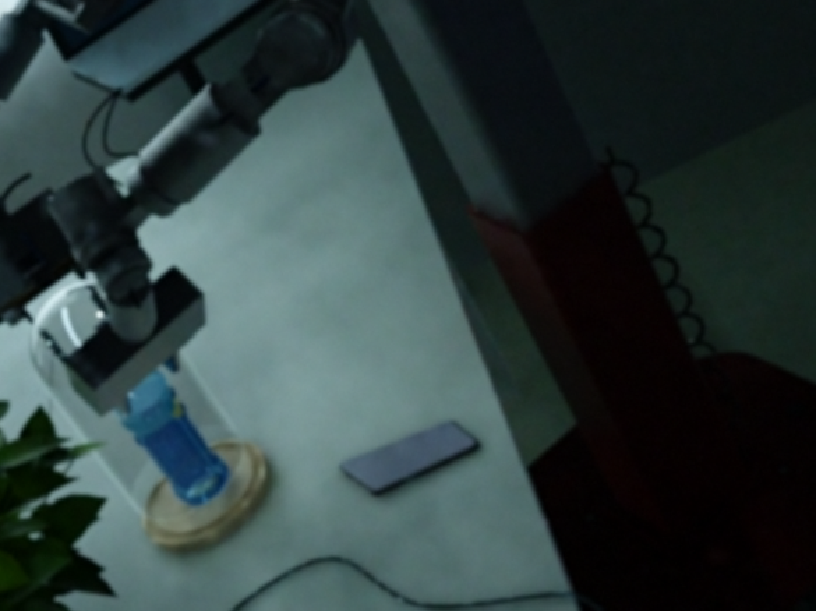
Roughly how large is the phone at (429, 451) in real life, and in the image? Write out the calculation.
Real span ≈ 14.2 cm
Endpoints: (354, 481), (472, 435)
Apparent span = √((472 − 354)² + (481 − 435)²) = 127 px
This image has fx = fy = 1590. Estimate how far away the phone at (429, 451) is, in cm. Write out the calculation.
Distance from the camera = focal length × real span / apparent span = 1590 × 14.2 / 127 = 177.8 cm
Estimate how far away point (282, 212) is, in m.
2.314
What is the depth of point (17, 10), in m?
1.878
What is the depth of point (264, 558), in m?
1.733
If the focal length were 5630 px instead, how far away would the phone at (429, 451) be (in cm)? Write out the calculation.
Distance from the camera = focal length × real span / apparent span = 5630 × 14.2 / 127 = 629.5 cm
